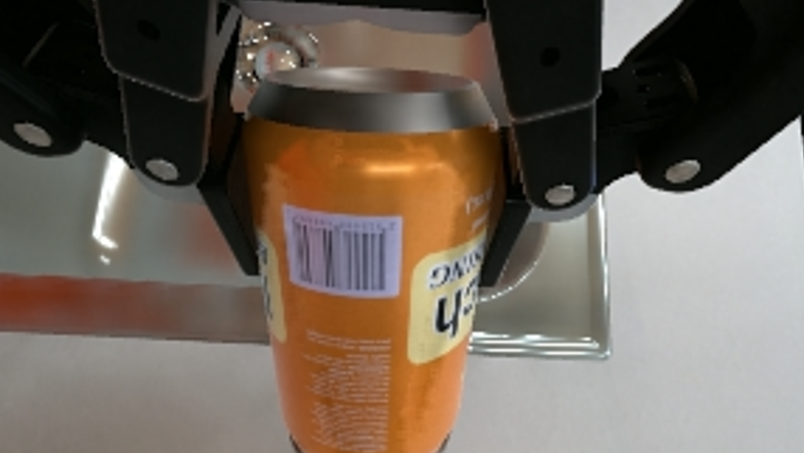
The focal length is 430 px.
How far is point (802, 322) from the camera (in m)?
0.22
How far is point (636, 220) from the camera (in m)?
0.22
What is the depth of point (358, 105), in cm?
7.3
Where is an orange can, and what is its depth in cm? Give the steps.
Position in the image: (349, 324)
Endpoints: (261, 279), (477, 279)
Span in the image = 477 - 261 = 216 px
Physical span ≈ 4.9 cm
Distance = focal length × physical span / span in the image = 430 × 4.9 / 216 = 9.8 cm
